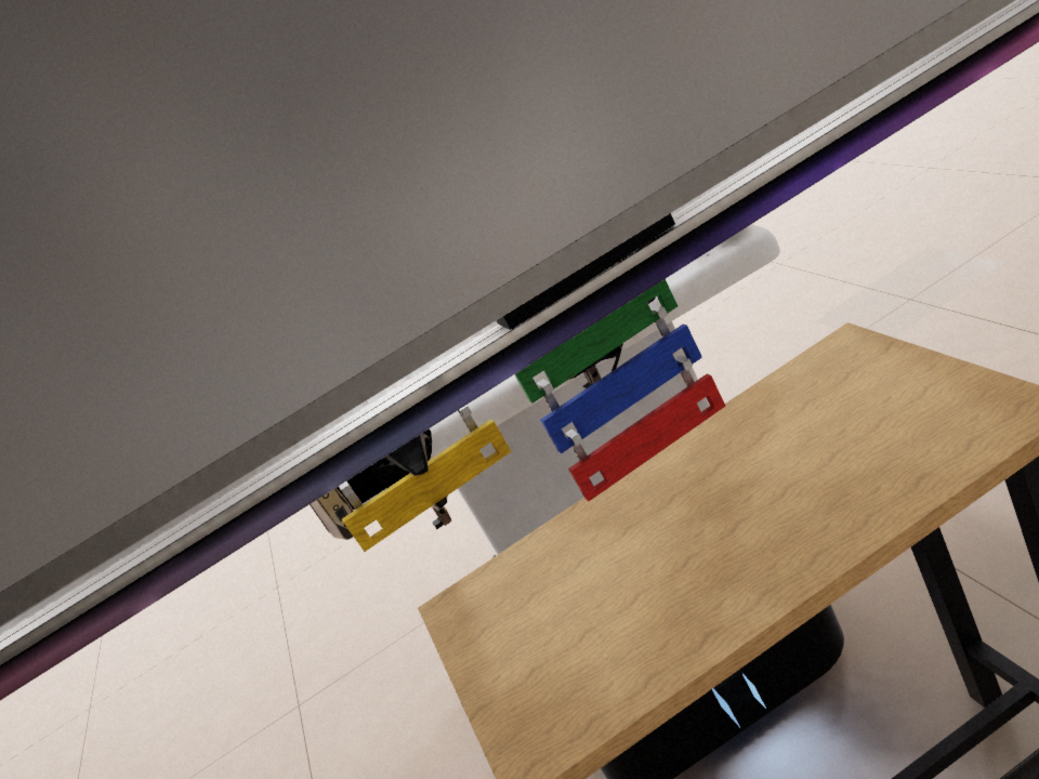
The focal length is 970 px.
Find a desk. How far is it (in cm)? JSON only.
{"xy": [894, 438], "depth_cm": 98.1}
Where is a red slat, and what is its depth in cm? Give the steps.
Location: (684, 416)
Edge pixels: (570, 472), (712, 375)
Size in the image = sqrt((712 - 570)^2 + (472 - 375)^2) = 172 px
Real size ≈ 16.1 cm
Depth = focal length * real size / size in the image = 970 * 16.1 / 172 = 90.8 cm
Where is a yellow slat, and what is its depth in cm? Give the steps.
Location: (463, 465)
Edge pixels: (345, 523), (494, 421)
Size in the image = sqrt((494 - 345)^2 + (523 - 421)^2) = 181 px
Real size ≈ 15.9 cm
Depth = focal length * real size / size in the image = 970 * 15.9 / 181 = 85.2 cm
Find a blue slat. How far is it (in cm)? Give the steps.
Location: (608, 406)
Edge pixels: (542, 423), (686, 324)
Size in the image = sqrt((686 - 542)^2 + (423 - 324)^2) = 175 px
Real size ≈ 16.1 cm
Depth = focal length * real size / size in the image = 970 * 16.1 / 175 = 89.2 cm
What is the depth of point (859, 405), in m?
1.058
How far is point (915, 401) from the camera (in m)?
1.016
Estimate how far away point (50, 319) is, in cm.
61.8
